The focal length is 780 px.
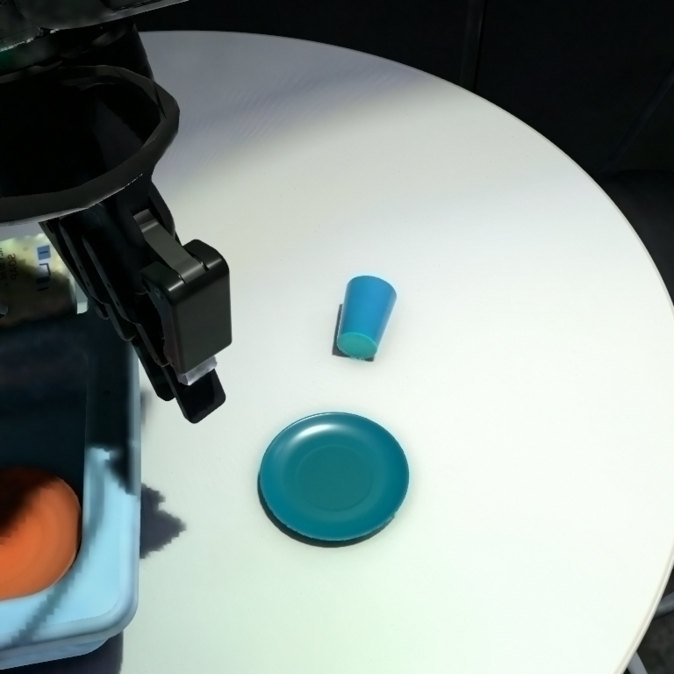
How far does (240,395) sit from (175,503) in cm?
9.5

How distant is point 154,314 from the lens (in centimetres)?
33.3

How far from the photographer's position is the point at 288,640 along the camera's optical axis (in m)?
0.45

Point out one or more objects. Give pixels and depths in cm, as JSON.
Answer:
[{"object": "blue cup", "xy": [354, 328], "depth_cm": 56.5}, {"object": "teal saucer", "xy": [354, 475], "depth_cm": 51.4}]

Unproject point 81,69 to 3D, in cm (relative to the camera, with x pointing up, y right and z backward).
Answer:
(8.6, -8.2, -25.2)

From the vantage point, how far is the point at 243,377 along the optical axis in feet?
1.89

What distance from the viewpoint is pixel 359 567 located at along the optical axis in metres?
0.48

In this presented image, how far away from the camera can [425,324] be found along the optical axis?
2.007 ft

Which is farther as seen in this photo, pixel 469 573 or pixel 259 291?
pixel 259 291

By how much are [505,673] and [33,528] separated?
0.28m

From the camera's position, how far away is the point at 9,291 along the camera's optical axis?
0.47 meters

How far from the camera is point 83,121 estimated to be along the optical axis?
0.27 metres

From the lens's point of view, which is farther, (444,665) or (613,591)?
(613,591)

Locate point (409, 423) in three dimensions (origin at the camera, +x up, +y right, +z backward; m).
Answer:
(-0.060, 0.051, -0.548)

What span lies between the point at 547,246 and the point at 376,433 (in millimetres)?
253

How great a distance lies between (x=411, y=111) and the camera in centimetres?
81.6

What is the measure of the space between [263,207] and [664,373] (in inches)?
14.39

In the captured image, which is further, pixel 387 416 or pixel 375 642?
pixel 387 416
